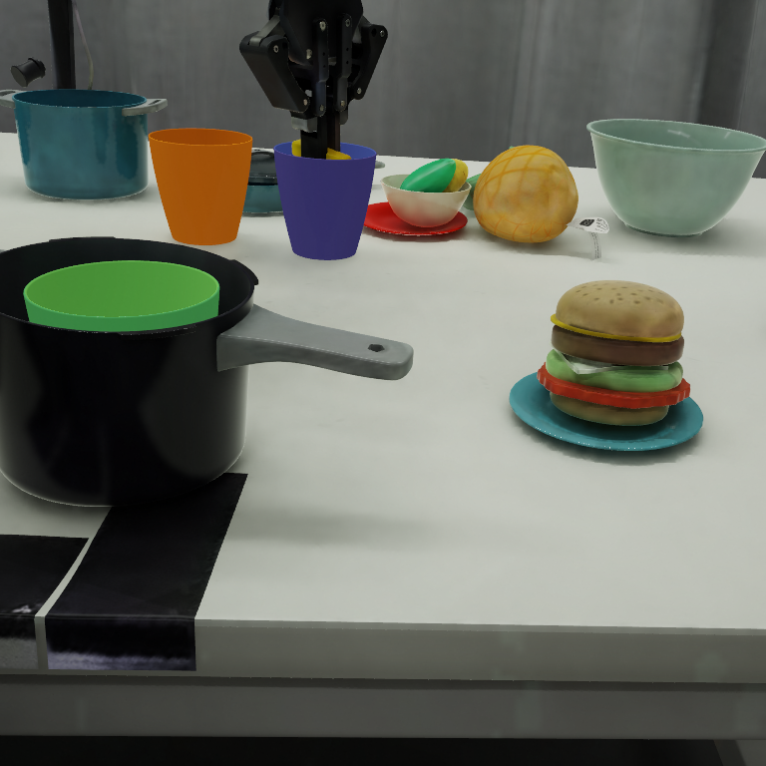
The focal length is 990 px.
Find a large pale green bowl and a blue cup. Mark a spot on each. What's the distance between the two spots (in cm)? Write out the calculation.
Large pale green bowl: at (669, 197), depth: about 87.1 cm
Blue cup: at (311, 188), depth: about 72.9 cm
Offset in the image plane: about 29.2 cm
Depth offset = 87.1 - 72.9 = 14.2 cm
Total distance = sqrt(offset in the image plane^2 + depth offset^2) = sqrt(29.2^2 + 14.2^2) = 32.5 cm
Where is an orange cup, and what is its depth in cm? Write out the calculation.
Position in the image: (210, 209)
Edges: (157, 187), (247, 187)
Apparent size = 247 - 157 = 90 px
Physical size: about 6.7 cm
Depth = focal length * physical size / apparent size = 990 * 6.7 / 90 = 73.7 cm
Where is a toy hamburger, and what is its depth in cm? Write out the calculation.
Position in the image: (628, 313)
Edges: (558, 300), (684, 314)
Apparent size = sqrt((684 - 558)^2 + (314 - 300)^2) = 127 px
Physical size: about 6.5 cm
Depth = focal length * physical size / apparent size = 990 * 6.5 / 127 = 50.7 cm
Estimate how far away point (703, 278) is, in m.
0.80
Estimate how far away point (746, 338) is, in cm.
66.8
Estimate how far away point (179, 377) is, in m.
0.39
